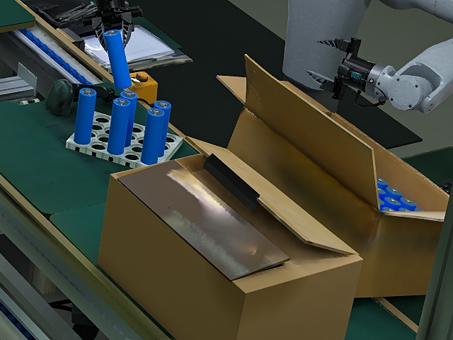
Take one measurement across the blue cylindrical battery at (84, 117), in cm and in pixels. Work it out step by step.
True size ~ 13.8 cm
Edge pixels: (81, 144), (88, 88)
Size in pixels = sqrt((88 - 81)**2 + (144 - 88)**2) = 56 px
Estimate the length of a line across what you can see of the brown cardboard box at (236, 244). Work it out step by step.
True size ~ 37.1 cm
Edge pixels: (167, 331), (280, 191)
Size in pixels = sqrt((280 - 167)**2 + (331 - 191)**2) = 180 px
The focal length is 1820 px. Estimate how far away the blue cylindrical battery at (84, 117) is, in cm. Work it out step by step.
Depth = focal length * true size / size in pixels = 1820 * 13.8 / 56 = 448.5 cm
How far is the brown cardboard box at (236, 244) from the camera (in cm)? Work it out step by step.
Depth = focal length * true size / size in pixels = 1820 * 37.1 / 180 = 375.1 cm
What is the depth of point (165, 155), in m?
4.271
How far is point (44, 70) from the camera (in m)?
4.727
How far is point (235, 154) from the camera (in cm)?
406.5
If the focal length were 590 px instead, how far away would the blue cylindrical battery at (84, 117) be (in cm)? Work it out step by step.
Depth = focal length * true size / size in pixels = 590 * 13.8 / 56 = 145.4 cm
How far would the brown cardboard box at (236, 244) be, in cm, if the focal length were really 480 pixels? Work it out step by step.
Depth = focal length * true size / size in pixels = 480 * 37.1 / 180 = 98.9 cm
